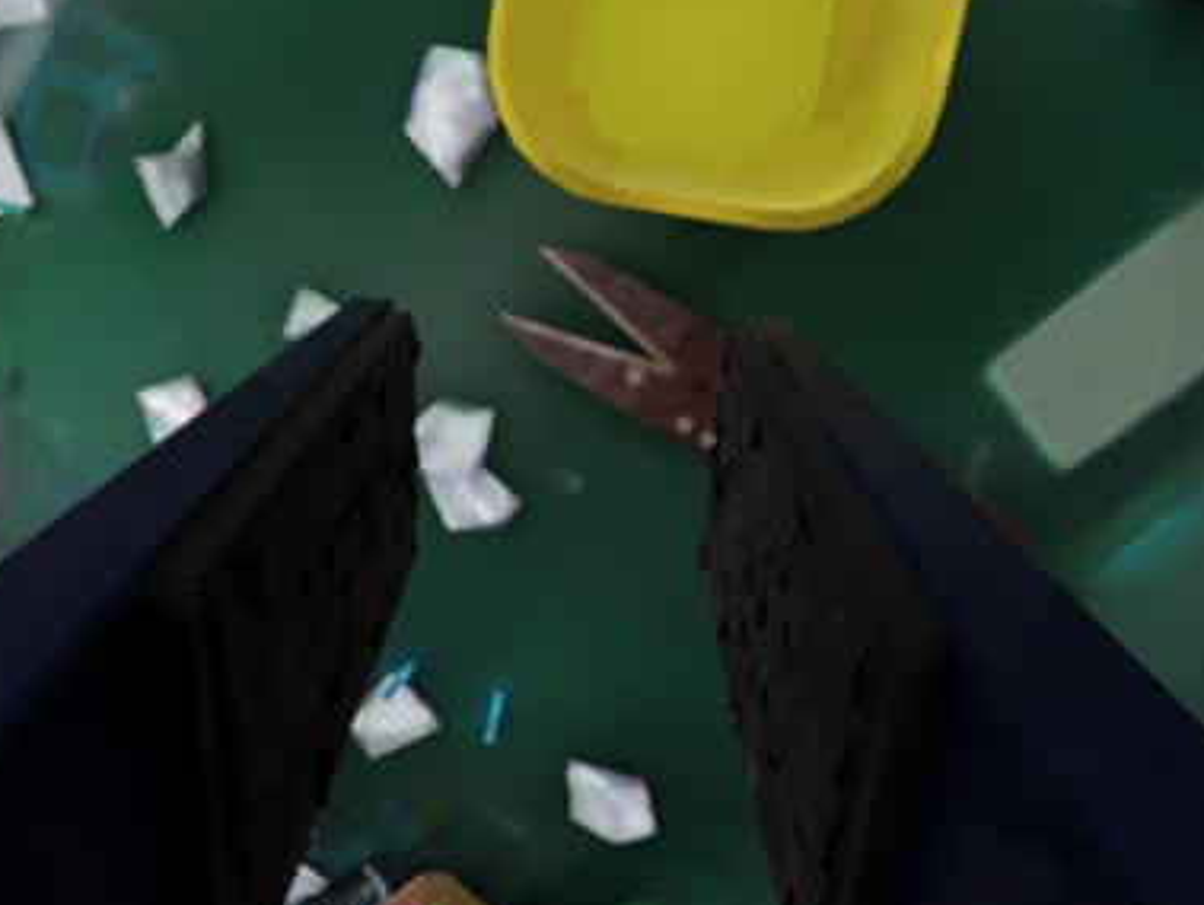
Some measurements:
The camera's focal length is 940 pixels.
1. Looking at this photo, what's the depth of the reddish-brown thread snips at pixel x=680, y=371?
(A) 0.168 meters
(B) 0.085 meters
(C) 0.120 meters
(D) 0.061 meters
(A) 0.168 meters
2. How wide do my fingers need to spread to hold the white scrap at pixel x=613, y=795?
0.017 meters.
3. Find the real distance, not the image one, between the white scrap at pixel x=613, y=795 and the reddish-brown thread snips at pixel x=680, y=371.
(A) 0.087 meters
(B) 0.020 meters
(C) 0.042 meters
(A) 0.087 meters
